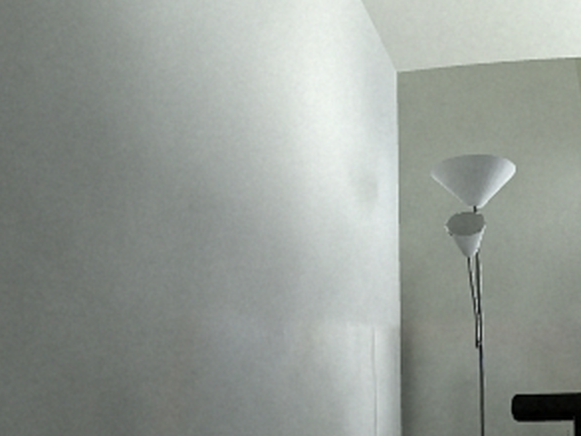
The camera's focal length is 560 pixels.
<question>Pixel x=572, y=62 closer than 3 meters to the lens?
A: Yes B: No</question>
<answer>A</answer>
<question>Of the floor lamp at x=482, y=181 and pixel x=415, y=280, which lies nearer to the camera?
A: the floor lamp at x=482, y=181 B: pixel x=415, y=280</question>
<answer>A</answer>
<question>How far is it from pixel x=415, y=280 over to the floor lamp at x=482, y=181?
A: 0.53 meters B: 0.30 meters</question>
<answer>A</answer>
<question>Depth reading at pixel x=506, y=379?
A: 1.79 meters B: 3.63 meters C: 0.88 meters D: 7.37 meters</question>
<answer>A</answer>
